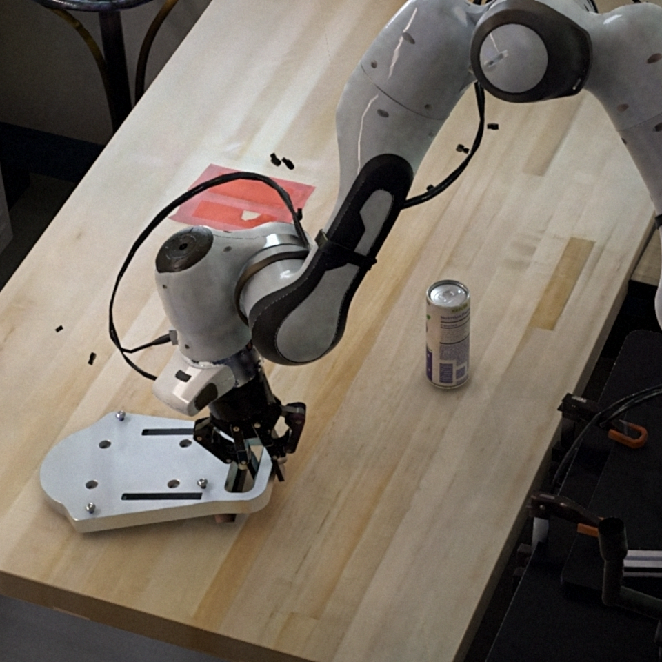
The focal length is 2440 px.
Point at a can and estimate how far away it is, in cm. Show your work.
Location: (455, 341)
Endpoints: (447, 388), (448, 279)
Size in the image = √((448 - 447)² + (388 - 279)²) = 109 px
True size ≈ 13.8 cm
Depth = focal length × true size / size in the image = 2440 × 13.8 / 109 = 308.9 cm
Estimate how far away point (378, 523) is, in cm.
281.7
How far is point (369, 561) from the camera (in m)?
2.772
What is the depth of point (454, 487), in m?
2.856
